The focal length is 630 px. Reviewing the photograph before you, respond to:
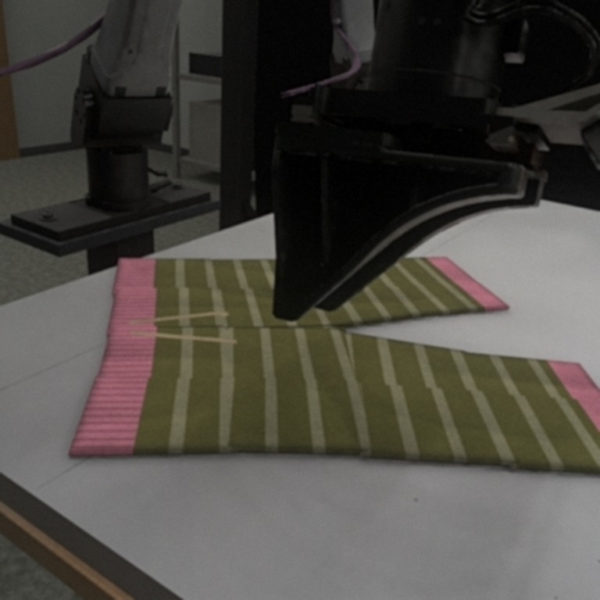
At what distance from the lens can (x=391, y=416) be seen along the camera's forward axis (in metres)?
0.371

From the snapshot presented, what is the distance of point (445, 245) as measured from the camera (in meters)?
0.683

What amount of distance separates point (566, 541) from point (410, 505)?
7.3 cm

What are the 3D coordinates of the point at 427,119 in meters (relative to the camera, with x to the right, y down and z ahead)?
(0.049, -0.069, 0.240)

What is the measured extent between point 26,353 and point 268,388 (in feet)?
0.542

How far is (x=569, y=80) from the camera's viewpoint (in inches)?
58.44

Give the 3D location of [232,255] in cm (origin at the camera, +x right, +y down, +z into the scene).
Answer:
(-6.5, -4.3, 61.1)

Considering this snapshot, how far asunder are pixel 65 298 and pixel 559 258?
0.493 meters

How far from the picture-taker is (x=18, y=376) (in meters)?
0.392

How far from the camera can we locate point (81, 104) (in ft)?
1.937

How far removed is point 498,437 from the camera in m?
0.358

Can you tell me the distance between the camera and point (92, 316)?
1.556 ft

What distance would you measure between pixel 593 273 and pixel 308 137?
482 mm

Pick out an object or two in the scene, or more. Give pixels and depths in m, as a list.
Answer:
- striped cloth (169, 389): 0.381 m

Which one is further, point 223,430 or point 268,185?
point 268,185

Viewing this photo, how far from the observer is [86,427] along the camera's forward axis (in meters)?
0.341

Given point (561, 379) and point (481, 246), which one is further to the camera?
point (481, 246)
